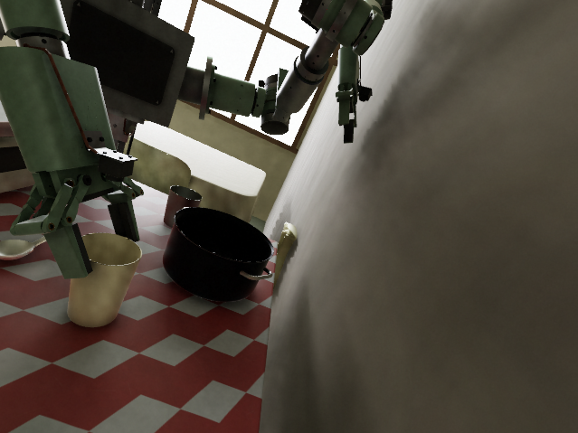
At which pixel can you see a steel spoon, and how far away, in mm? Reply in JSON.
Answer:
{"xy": [10, 247], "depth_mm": 348}

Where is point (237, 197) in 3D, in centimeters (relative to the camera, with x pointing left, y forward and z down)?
(23.7, 129.3, -7.8)

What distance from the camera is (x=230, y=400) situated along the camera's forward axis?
0.308 metres

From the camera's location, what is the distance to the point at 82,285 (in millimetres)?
286

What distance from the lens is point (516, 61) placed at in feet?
1.045

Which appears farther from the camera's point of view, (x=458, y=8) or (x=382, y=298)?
(x=458, y=8)

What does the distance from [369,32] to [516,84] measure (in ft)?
0.959

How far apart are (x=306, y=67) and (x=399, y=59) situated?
0.941 ft

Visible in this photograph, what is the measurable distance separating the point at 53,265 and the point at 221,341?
0.243 meters

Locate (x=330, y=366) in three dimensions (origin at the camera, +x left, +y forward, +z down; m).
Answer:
(-0.054, 0.399, 0.207)

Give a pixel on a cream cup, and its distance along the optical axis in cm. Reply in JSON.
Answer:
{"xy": [105, 254], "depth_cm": 33.6}

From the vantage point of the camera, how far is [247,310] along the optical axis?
465mm

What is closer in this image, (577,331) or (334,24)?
(577,331)

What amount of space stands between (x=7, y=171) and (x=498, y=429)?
2.136 ft

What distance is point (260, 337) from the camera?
0.421 meters

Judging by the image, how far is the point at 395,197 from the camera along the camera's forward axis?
44.2 cm

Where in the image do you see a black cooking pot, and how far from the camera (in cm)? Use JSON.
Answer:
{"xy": [228, 272], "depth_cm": 42.5}

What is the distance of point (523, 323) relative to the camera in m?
0.192

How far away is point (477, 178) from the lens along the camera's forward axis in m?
0.294

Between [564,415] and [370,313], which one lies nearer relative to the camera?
[564,415]
